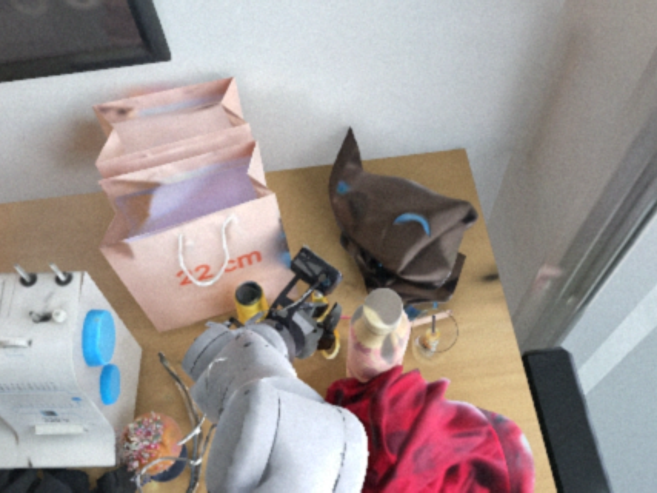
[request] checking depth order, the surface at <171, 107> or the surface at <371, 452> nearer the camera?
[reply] The surface at <371, 452>
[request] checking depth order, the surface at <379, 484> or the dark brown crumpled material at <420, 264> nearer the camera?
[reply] The surface at <379, 484>
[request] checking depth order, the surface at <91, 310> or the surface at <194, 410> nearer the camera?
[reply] The surface at <91, 310>
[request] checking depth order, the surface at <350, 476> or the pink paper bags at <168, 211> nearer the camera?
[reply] The surface at <350, 476>
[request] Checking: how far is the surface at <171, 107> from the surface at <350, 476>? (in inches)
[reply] 26.5 inches
